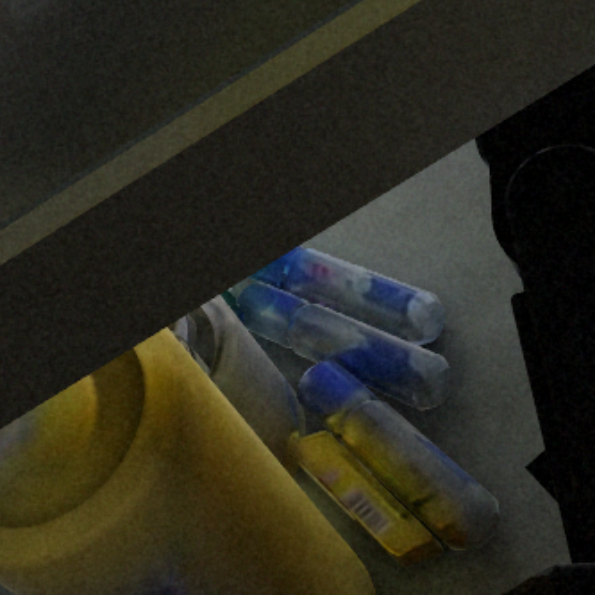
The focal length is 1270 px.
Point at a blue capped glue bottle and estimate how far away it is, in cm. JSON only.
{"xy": [395, 454], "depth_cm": 65.9}
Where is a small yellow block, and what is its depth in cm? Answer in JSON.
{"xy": [372, 504], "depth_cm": 66.2}
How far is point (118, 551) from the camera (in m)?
0.462
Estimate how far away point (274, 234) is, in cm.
31.9
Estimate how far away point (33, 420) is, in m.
0.513
